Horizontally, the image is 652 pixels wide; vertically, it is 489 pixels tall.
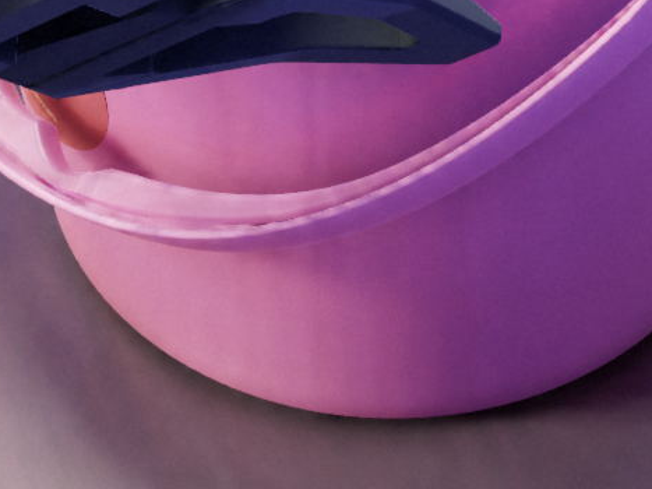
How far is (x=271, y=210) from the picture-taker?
77.7cm

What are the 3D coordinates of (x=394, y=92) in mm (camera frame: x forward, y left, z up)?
(773, -13, 28)

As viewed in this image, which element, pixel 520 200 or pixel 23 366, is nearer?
pixel 520 200

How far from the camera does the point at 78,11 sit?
26.67 inches

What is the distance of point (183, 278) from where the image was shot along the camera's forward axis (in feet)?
2.80

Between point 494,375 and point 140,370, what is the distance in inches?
3.10

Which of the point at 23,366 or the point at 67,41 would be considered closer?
the point at 67,41

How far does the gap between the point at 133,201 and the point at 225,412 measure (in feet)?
0.31

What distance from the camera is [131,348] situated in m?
0.89

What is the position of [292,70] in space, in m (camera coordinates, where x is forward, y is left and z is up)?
(0.771, 0.006, 0.032)

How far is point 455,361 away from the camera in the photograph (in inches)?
33.70

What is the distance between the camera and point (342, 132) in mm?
785

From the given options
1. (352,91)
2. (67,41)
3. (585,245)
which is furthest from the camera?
(585,245)

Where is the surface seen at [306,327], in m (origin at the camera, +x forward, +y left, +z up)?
(0.848, 0.004, -0.017)

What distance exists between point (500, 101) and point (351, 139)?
0.03 meters

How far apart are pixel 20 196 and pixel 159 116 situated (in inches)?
4.81

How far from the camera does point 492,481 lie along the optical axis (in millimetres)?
867

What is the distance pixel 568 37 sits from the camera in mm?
769

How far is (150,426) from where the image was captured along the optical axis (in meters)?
0.88

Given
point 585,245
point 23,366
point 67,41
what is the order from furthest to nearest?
1. point 23,366
2. point 585,245
3. point 67,41

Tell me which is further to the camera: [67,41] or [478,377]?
[478,377]

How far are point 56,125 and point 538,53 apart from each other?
0.401 feet

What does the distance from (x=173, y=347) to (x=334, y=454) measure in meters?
0.04
